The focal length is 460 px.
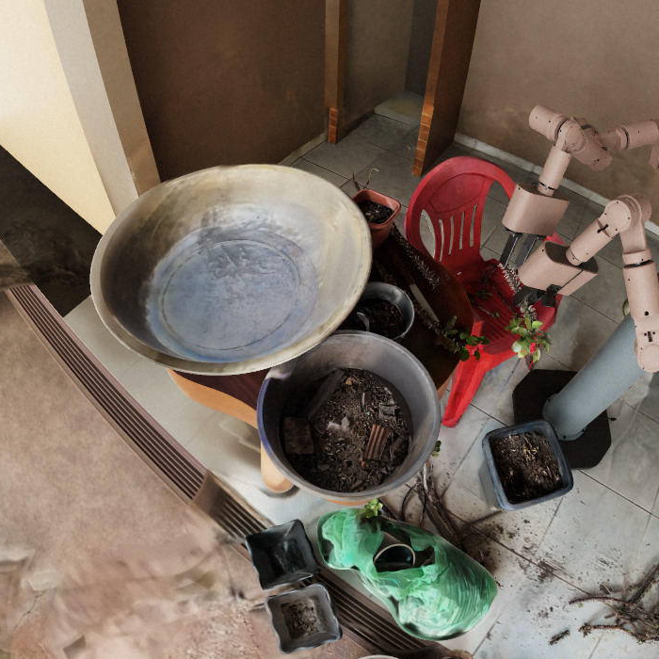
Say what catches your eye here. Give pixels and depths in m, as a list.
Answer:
- green plastic bag (440, 586): 1.109 m
- thorny branch (527, 347): 0.882 m
- large round basin (248, 277): 1.048 m

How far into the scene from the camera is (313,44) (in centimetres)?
213.2

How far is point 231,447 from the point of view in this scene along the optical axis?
1.642 metres

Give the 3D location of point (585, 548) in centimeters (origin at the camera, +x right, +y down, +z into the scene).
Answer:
(96.6, 84.3, 141.5)

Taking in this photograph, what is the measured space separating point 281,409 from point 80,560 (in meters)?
1.222

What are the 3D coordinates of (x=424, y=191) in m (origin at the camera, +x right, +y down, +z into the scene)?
(0.302, -0.432, 1.378)

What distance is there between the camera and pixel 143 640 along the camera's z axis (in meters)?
1.228

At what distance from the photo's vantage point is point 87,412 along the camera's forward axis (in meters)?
1.693

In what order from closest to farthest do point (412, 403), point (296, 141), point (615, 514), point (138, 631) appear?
1. point (412, 403)
2. point (138, 631)
3. point (615, 514)
4. point (296, 141)

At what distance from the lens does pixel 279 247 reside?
110.5 centimetres

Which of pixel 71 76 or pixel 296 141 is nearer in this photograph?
pixel 71 76

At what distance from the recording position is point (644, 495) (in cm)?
151.7

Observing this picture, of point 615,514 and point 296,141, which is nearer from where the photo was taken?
point 615,514

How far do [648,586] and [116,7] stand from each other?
2745mm

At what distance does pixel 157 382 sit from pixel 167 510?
53.5 centimetres

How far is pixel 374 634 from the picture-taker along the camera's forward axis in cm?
128.7

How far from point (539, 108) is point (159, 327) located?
95.0cm

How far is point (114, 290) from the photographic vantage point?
2.936 feet
